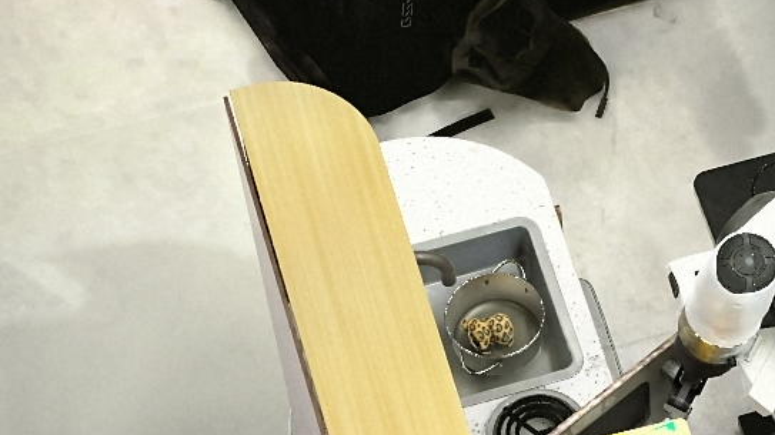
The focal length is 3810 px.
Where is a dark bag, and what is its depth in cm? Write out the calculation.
Pixel: (553, 69)
Opposite edges: (452, 75), (549, 8)
Size in the image = √((549 - 452)² + (75 - 8)²) = 118 px
Actual size ≈ 17.6 cm
Depth = focal length · actual size / size in the image = 3810 · 17.6 / 118 = 568.3 cm
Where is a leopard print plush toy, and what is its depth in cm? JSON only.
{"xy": [498, 333], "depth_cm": 490.9}
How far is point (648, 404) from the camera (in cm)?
445.9
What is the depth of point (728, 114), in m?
5.727
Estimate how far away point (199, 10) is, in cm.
583.3
